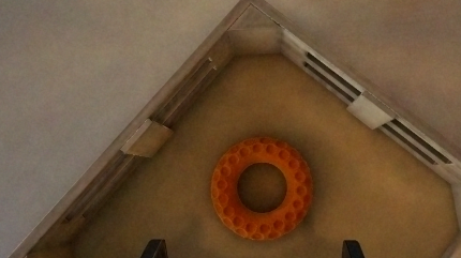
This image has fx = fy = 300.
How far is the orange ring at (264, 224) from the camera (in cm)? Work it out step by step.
Real span ≈ 8.8 cm
Edges: (262, 137), (262, 240)
Span in pixels = 240 − 137 = 103 px
Distance = focal length × real span ÷ span in pixels = 300 × 8.8 ÷ 103 = 25.6 cm
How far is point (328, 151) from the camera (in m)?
0.28
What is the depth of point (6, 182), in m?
0.28
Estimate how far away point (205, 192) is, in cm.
27.1
